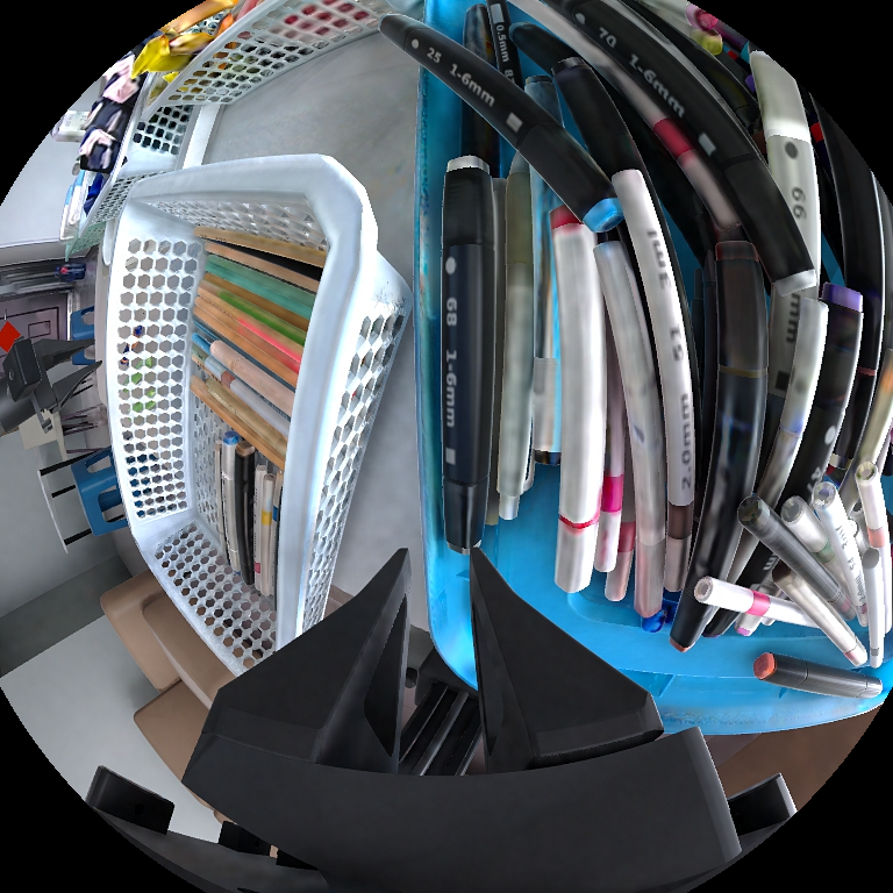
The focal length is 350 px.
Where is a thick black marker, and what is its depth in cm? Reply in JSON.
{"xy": [464, 352], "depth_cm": 11.2}
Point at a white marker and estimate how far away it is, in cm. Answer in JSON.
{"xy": [658, 293], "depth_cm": 7.3}
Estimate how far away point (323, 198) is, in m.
0.07
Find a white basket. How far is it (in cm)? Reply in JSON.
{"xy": [362, 279], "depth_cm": 6.8}
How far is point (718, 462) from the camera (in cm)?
8.2
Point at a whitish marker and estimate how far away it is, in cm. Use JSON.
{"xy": [648, 457], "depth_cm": 9.6}
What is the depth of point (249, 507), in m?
0.23
